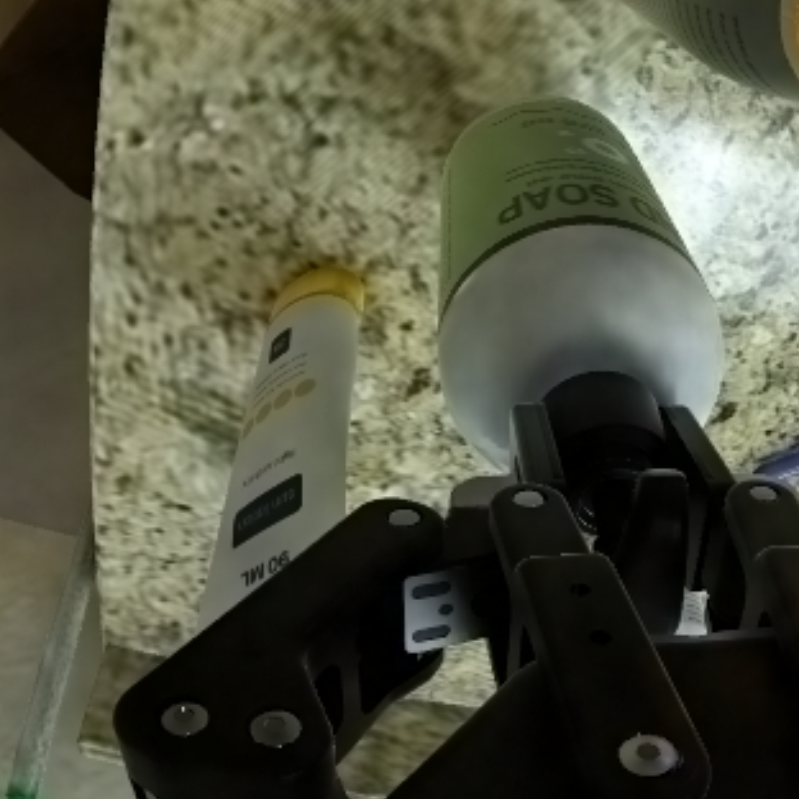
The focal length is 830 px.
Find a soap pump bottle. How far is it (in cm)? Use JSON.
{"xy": [587, 247], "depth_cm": 16.6}
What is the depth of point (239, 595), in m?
0.228
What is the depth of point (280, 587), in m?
0.100
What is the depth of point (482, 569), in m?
0.117
